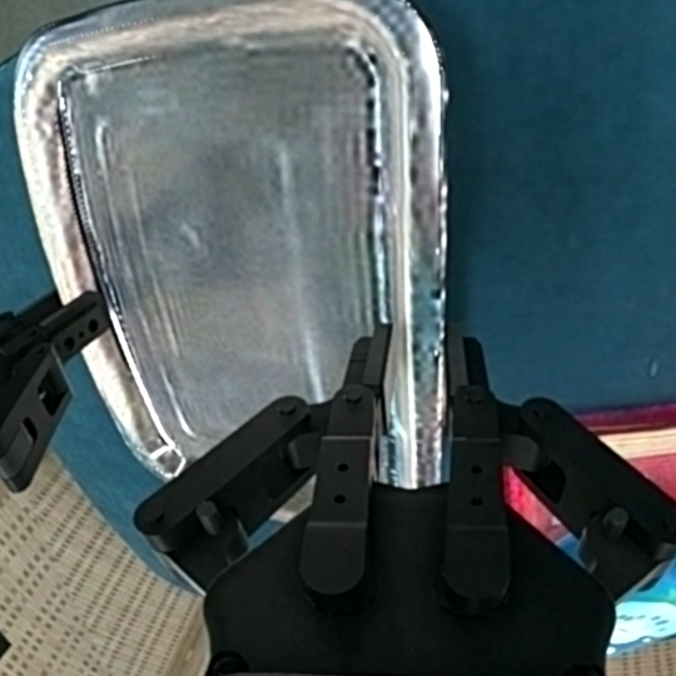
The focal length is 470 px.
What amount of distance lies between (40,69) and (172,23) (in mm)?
81

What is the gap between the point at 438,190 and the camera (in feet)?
0.408

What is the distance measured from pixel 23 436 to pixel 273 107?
147mm

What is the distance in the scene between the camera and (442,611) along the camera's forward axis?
0.257 ft

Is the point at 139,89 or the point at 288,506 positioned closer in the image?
the point at 139,89

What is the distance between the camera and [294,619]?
0.081 m

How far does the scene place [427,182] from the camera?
0.124 meters

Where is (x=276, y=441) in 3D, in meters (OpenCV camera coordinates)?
(-0.017, 0.027, 0.121)

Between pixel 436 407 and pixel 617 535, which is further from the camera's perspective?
pixel 436 407

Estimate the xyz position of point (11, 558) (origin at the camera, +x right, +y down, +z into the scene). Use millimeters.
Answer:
(-485, 337, 527)

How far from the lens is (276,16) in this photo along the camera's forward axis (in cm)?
11.5

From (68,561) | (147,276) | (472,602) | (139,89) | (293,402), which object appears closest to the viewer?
(472,602)

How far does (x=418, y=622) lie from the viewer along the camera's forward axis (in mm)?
77

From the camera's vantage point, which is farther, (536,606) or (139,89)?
(139,89)

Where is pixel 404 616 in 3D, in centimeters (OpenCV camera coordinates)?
(1.0, 5.4, 7.9)

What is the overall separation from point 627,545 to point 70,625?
0.835 m

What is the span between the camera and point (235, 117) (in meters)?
0.149

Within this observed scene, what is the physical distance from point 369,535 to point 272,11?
0.457ft

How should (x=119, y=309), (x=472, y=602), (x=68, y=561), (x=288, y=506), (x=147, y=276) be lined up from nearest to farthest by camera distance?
1. (x=472, y=602)
2. (x=147, y=276)
3. (x=119, y=309)
4. (x=288, y=506)
5. (x=68, y=561)

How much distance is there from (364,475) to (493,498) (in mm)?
29

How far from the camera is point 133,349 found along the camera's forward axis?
24.2 centimetres

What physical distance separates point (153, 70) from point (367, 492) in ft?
0.525

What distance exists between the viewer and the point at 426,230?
5.22 inches
